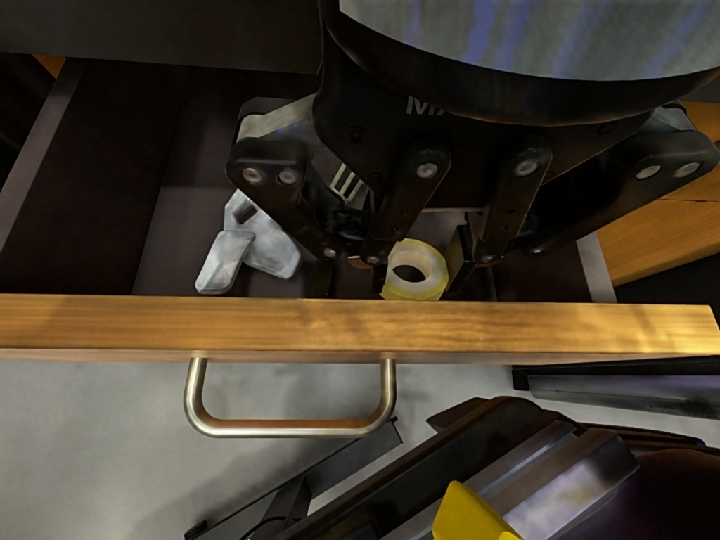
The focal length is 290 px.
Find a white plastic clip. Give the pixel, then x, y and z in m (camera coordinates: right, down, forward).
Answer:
[280,261], at (-0.056, -0.006, 0.205)

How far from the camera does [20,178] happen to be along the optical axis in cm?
13.8

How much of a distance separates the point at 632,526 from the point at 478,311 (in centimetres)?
6.4

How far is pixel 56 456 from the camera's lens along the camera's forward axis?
2.521 feet

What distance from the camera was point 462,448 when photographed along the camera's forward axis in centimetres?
10.8

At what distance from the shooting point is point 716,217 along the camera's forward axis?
1.007 feet

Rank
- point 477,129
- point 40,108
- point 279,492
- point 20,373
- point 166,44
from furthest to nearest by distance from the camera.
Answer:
1. point 20,373
2. point 279,492
3. point 40,108
4. point 166,44
5. point 477,129

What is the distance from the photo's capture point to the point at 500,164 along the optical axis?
75 millimetres

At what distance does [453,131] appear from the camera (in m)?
0.072

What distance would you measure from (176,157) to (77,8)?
133mm

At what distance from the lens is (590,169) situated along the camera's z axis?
106mm

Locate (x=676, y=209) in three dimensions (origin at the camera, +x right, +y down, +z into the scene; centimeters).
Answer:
(31.7, -6.0, 29.3)

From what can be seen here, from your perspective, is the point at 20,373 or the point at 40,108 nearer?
the point at 40,108

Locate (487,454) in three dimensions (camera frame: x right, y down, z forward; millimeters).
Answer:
(47, 68, 107)

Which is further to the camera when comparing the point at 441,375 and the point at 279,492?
the point at 441,375

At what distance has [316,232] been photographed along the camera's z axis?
0.352ft

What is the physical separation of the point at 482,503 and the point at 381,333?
54mm

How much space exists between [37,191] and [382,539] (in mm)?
207
